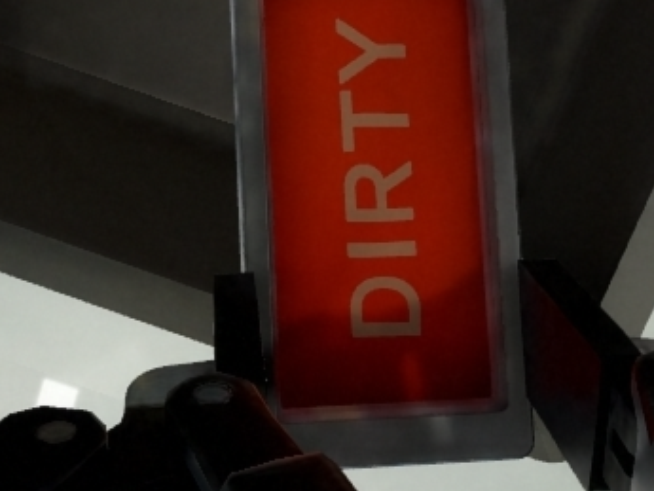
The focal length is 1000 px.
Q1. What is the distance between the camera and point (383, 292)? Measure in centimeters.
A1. 17.4 centimetres

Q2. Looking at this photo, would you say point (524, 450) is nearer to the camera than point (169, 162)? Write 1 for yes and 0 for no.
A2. 1

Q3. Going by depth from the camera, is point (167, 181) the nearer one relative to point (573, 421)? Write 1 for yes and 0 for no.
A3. 0

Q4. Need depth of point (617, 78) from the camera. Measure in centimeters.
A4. 41.9 centimetres

